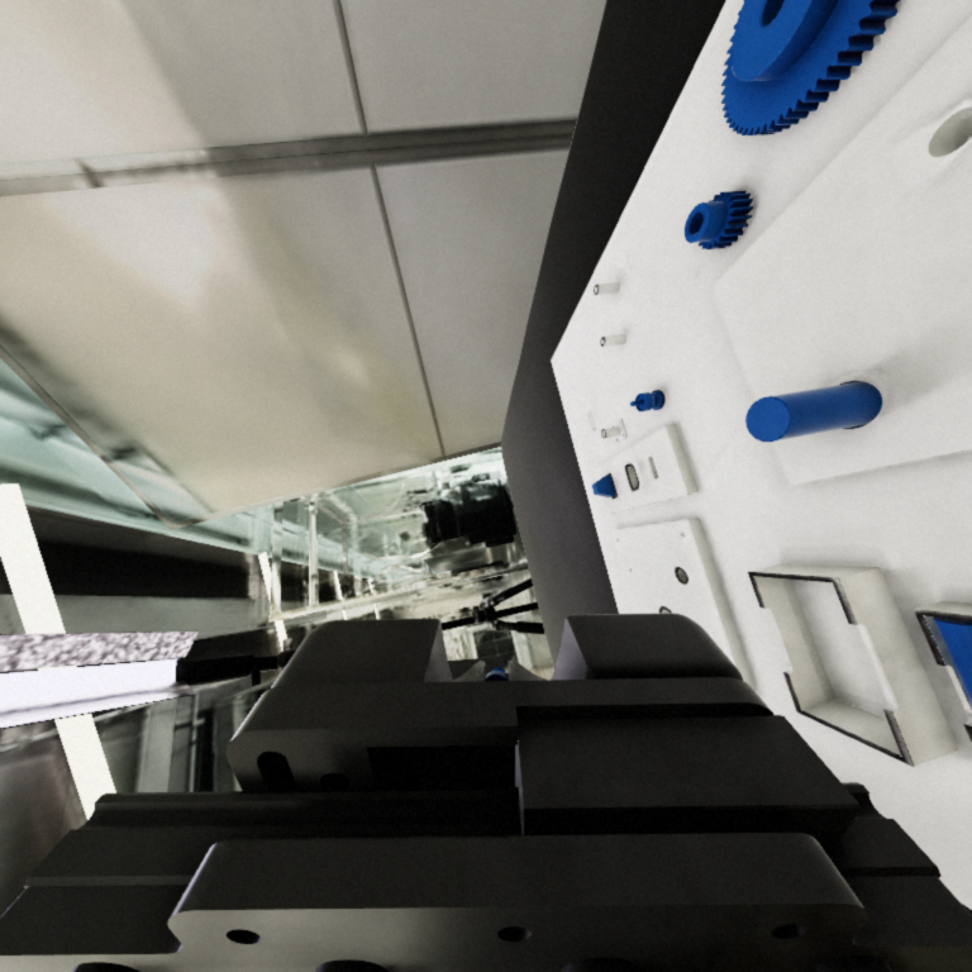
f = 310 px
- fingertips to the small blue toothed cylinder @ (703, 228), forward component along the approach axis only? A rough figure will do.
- ~8 centimeters
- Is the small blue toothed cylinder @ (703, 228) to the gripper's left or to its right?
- Right
